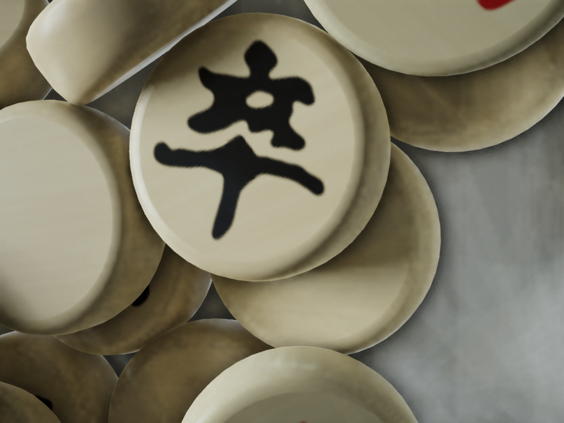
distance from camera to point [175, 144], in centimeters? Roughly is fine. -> 11 centimeters from the camera.
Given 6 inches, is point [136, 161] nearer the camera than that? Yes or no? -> Yes.
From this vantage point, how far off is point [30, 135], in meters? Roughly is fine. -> 0.12 meters or so.
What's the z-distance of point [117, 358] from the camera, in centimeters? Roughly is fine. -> The depth is 15 centimeters.
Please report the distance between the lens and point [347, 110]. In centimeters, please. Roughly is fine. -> Estimated at 10 centimeters.
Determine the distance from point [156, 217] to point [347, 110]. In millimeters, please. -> Around 38 millimeters, point to point.
